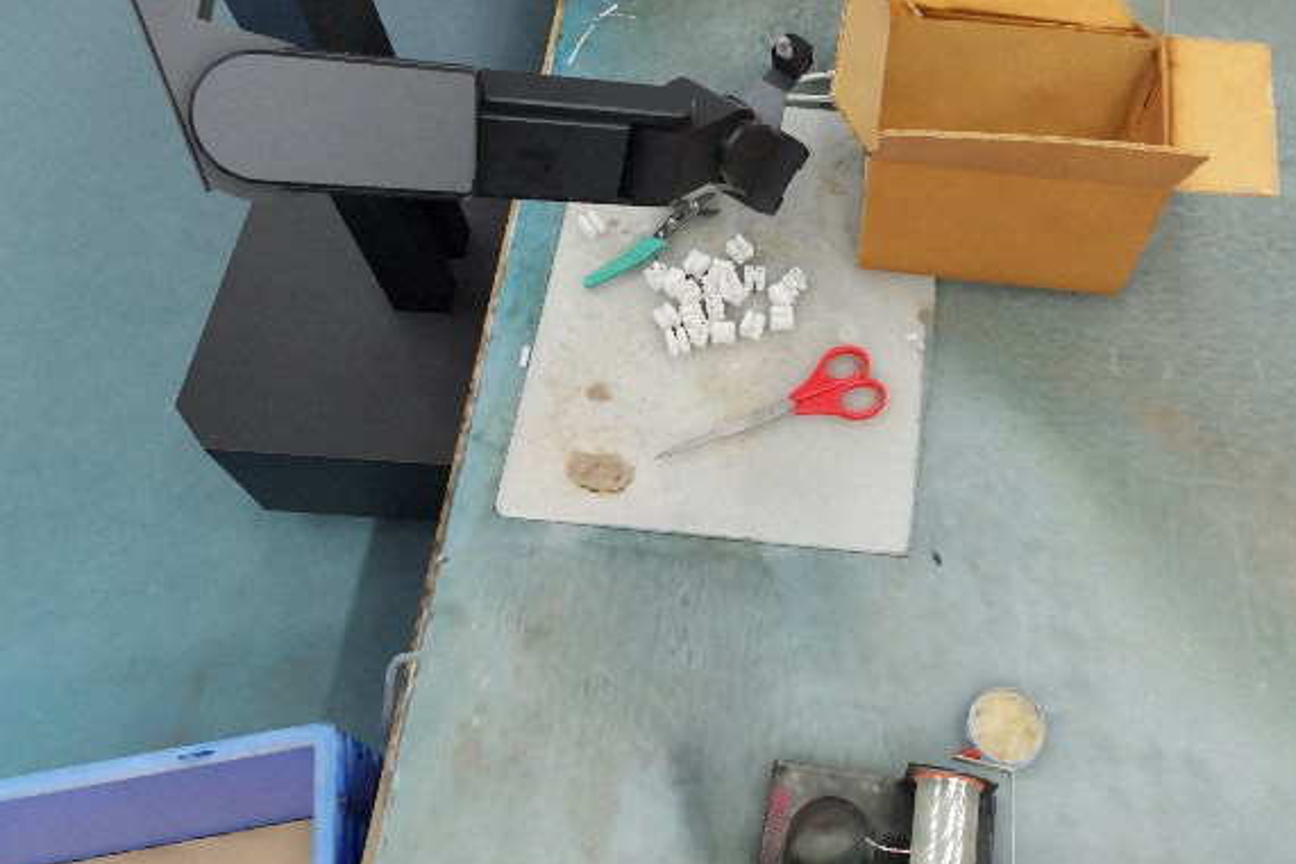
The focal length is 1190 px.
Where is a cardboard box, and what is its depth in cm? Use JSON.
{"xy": [1061, 153], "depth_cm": 85.8}
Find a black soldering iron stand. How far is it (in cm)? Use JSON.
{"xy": [815, 824], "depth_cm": 82.5}
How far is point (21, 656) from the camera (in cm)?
169.5
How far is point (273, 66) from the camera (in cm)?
70.8
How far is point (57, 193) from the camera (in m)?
2.120
